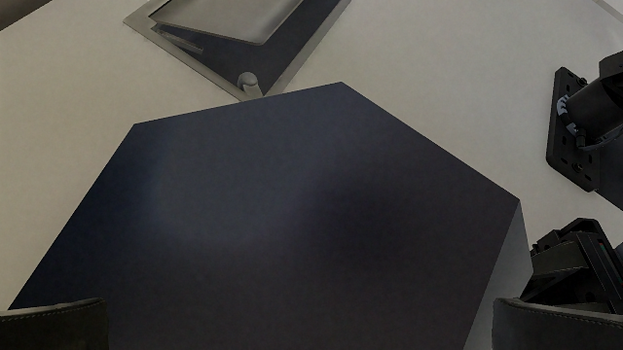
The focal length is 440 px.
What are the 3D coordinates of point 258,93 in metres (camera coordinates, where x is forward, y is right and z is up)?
(0.391, -0.047, 0.072)

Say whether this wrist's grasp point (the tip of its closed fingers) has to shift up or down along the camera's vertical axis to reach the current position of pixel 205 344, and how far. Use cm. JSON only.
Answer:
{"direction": "down", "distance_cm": 2.4}

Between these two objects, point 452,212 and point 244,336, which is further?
point 452,212

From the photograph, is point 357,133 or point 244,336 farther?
point 357,133

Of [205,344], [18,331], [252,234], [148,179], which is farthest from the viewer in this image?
[148,179]

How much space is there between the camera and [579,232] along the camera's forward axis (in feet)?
0.940

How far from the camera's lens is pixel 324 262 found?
16.4cm

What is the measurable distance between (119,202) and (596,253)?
0.280 metres

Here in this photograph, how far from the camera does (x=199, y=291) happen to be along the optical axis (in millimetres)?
160

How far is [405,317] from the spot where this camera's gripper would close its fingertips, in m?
0.065

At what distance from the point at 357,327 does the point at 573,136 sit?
511 millimetres

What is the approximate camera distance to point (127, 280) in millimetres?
165

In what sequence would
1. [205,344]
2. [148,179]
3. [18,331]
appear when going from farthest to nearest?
[148,179], [205,344], [18,331]

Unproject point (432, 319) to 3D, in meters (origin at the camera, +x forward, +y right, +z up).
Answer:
(0.148, 0.041, -0.049)

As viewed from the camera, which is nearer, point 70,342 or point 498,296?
point 70,342

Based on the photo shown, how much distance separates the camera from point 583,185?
1.675 ft

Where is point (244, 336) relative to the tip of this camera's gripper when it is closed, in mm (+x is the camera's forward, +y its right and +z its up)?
(53, -20, -21)

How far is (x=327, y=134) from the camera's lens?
0.204 metres

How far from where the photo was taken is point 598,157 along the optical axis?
544 millimetres

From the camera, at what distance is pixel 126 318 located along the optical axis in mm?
156

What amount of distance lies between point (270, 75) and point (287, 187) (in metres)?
0.377

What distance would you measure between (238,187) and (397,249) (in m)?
0.071

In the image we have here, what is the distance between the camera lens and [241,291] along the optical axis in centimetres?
15.9

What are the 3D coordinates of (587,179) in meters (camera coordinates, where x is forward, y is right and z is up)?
(0.511, 0.319, -0.005)

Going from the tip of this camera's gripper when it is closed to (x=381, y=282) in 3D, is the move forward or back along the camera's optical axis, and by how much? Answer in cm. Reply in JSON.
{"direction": "forward", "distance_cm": 6.2}
